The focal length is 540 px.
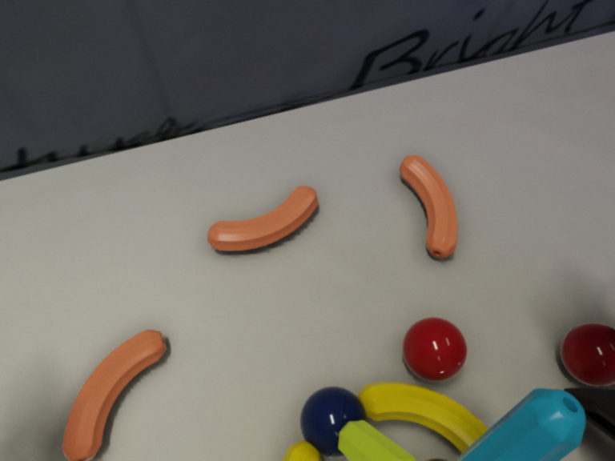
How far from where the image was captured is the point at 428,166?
36.1cm

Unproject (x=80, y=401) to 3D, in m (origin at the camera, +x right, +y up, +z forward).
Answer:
(-0.117, -0.088, 0.279)

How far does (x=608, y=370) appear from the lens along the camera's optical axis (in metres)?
0.29

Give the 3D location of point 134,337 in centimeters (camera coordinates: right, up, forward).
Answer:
(-9.5, -5.8, 29.7)

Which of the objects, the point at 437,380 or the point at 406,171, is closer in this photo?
the point at 437,380

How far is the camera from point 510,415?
0.17 metres

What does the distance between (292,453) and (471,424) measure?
0.301ft

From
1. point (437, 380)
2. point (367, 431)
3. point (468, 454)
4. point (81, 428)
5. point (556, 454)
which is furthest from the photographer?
point (437, 380)

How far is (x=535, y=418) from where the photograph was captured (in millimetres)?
162

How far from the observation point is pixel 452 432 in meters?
0.28

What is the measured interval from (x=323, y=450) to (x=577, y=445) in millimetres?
138

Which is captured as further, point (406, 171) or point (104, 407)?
point (406, 171)

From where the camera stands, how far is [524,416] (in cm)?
16.5

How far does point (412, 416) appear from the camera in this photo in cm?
28.1

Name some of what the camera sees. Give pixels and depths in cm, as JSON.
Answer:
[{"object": "orange curved cylinder", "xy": [85, 427], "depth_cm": 27.2}]

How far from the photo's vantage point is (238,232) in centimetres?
32.9

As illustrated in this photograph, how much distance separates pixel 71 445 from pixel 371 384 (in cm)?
15.4

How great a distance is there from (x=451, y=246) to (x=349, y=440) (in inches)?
5.54
